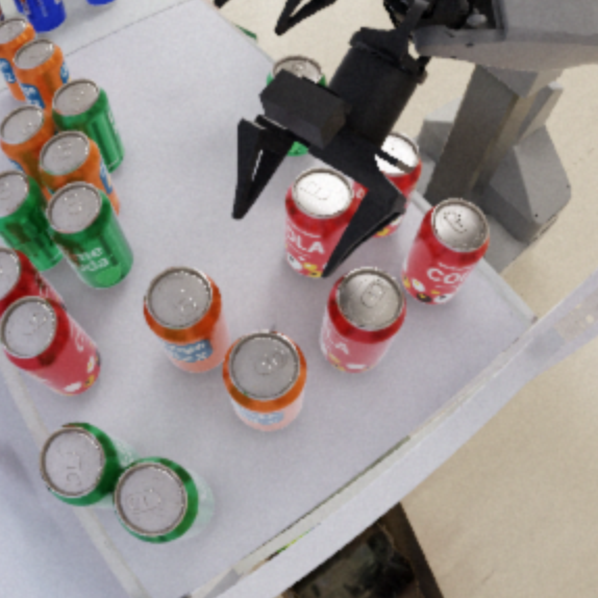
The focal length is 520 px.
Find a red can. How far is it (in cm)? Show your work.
Location: (361, 332)
Endpoints: (327, 303), (395, 337)
Span in pixels = sqrt((395 - 327)^2 + (337 - 303)^2) = 76 px
Real span: about 6.2 cm
Distance from the camera = focal length * real span / span in pixels = 520 * 6.2 / 76 = 42.4 cm
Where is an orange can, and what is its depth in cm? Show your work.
Location: (186, 326)
Endpoints: (154, 336), (222, 302)
Span in pixels = sqrt((222 - 154)^2 + (336 - 302)^2) = 76 px
Real span: about 6.2 cm
Distance from the camera = focal length * real span / span in pixels = 520 * 6.2 / 76 = 42.4 cm
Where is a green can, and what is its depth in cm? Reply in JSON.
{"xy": [148, 482], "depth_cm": 33.6}
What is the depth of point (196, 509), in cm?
34.0
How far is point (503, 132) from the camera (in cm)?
110.3
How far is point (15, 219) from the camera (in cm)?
42.8
